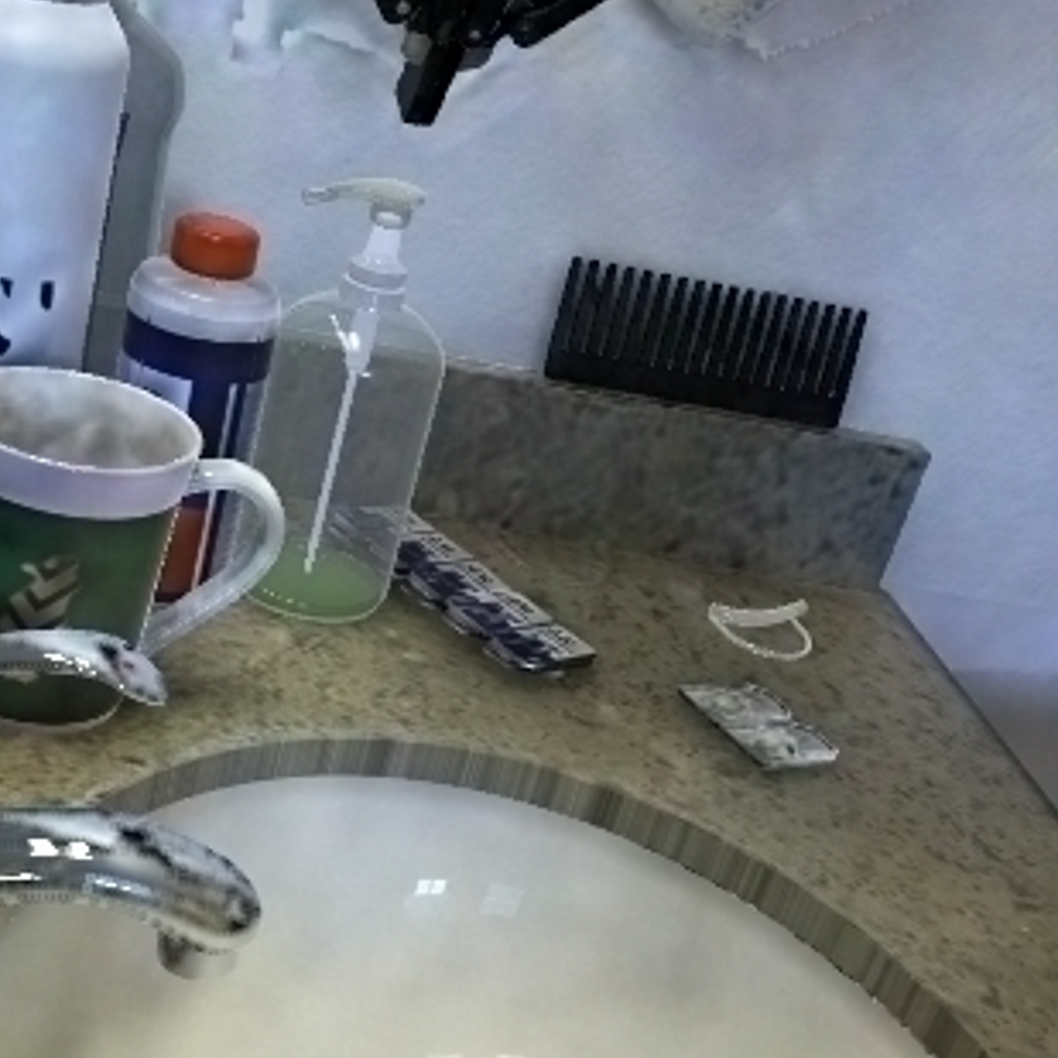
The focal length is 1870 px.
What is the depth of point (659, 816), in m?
0.72
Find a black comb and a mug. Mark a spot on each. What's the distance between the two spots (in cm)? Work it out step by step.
Black comb: pixel (734, 392), depth ≈ 91.4 cm
Mug: pixel (63, 501), depth ≈ 62.0 cm
Difference in the image plane ≈ 31.0 cm
Depth difference = 91.4 - 62.0 = 29.4 cm
Total distance = sqrt(difference in the image plane^2 + depth difference^2) = sqrt(31.0^2 + 29.4^2) = 42.7 cm
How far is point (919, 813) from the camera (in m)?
0.77
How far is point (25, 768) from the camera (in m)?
0.66
